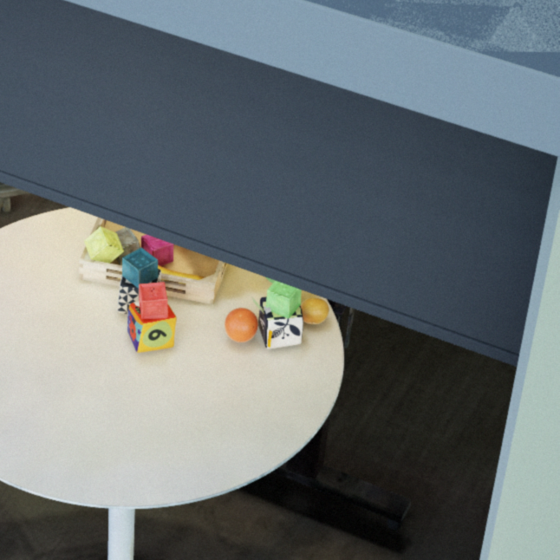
Input: Tell me how wide the orange ball seen at column 237, row 324 is. (in meters)
Output: Looks like 0.07 meters.
